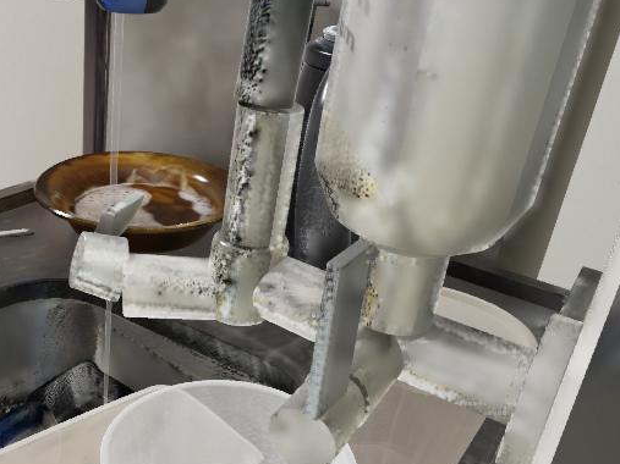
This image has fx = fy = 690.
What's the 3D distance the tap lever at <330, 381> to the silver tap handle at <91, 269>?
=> 10.4 cm
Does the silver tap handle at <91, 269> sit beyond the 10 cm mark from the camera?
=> Yes
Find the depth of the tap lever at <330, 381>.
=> 17.2 cm
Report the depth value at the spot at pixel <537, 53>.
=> 16.4 cm
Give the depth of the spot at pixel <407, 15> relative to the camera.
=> 16.2 cm
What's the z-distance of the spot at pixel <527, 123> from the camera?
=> 17.2 cm
